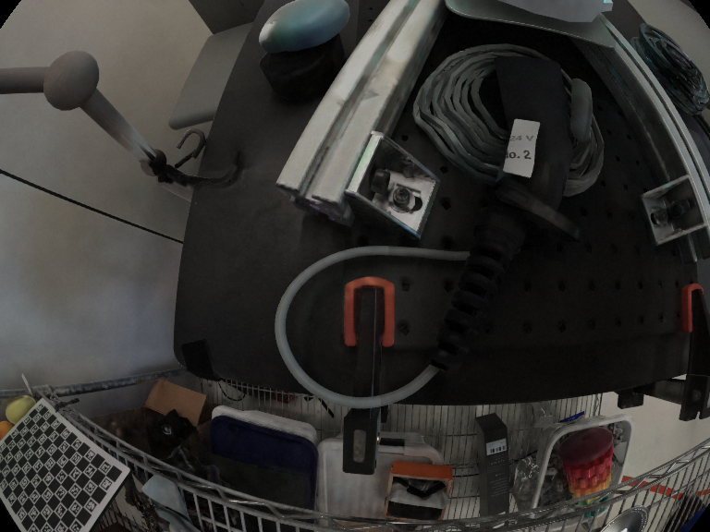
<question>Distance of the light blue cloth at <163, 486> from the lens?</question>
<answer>201 mm.</answer>
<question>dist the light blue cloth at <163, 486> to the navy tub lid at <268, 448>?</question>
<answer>Somewhere around 431 mm.</answer>
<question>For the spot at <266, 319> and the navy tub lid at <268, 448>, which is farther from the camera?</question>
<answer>Probably the navy tub lid at <268, 448>.</answer>
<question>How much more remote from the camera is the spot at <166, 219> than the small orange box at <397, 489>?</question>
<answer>362 mm, approximately.</answer>
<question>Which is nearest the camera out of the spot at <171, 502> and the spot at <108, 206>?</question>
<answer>The spot at <171, 502> is the nearer one.</answer>
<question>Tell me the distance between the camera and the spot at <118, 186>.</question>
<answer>Its depth is about 631 mm.</answer>
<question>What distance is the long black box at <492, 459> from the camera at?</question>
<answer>Estimated at 567 mm.</answer>
